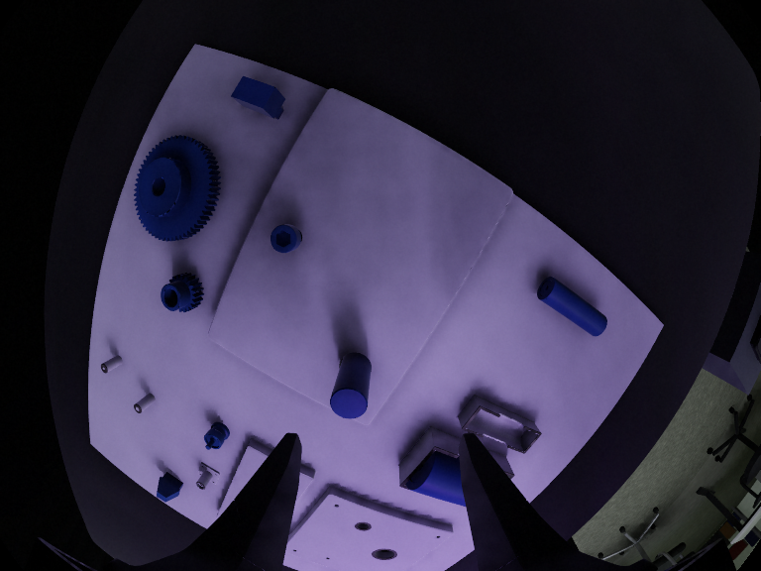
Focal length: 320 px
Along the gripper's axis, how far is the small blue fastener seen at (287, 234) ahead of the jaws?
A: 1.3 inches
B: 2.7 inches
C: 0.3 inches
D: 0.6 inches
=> B
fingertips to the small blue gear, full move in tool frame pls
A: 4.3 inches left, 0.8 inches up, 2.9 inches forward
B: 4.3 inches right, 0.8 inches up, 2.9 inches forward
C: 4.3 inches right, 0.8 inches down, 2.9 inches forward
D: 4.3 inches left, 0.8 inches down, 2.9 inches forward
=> A
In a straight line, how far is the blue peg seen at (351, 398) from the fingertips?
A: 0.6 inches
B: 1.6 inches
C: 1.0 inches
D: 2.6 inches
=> C
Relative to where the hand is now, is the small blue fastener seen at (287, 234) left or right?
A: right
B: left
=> B
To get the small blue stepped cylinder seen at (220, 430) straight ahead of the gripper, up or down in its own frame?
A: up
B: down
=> B
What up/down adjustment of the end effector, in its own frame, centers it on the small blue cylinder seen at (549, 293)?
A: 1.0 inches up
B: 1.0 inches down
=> A
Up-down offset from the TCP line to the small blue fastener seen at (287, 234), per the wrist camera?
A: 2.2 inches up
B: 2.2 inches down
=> A
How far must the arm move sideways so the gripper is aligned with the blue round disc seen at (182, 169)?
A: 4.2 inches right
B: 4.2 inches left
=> B
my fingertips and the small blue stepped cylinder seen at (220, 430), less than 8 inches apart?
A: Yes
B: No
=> A
